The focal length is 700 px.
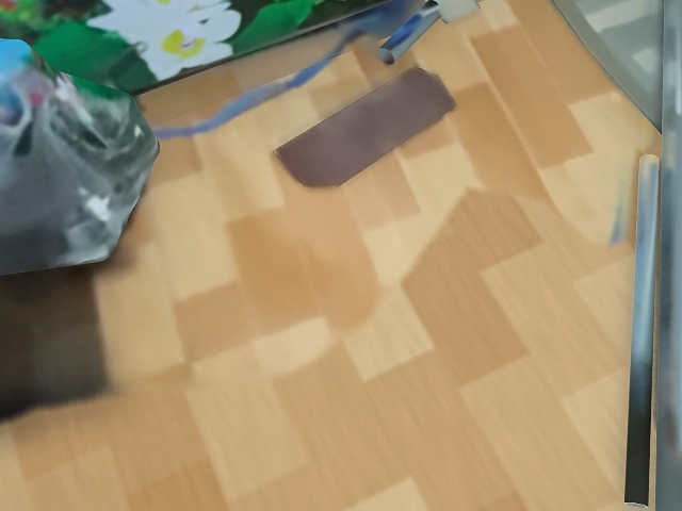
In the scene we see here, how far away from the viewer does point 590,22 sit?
0.923 meters

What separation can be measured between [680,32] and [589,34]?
0.352 feet

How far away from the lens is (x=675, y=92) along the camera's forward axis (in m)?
0.840

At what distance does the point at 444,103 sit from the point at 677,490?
49.7 cm

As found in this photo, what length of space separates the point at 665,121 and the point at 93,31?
662 mm

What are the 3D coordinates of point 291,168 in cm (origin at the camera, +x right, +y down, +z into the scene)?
(-5.9, -10.3, 83.1)

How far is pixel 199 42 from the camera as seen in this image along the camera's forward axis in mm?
842

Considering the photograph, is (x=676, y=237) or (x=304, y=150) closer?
(x=676, y=237)

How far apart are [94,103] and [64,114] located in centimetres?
4.0

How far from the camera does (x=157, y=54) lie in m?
0.829

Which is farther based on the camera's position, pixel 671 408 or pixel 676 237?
pixel 676 237

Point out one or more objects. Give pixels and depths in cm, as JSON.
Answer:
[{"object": "flat mauve-brown strip", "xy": [396, 109], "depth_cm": 86.7}, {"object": "long thin pipe", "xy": [644, 389], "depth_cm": 69.4}]

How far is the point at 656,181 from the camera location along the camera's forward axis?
800 mm

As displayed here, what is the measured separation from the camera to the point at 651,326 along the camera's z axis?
724 mm

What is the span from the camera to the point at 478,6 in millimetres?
934

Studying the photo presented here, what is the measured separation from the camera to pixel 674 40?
2.871 feet

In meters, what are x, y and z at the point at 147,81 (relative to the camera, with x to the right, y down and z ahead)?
(-0.236, -0.213, 0.857)
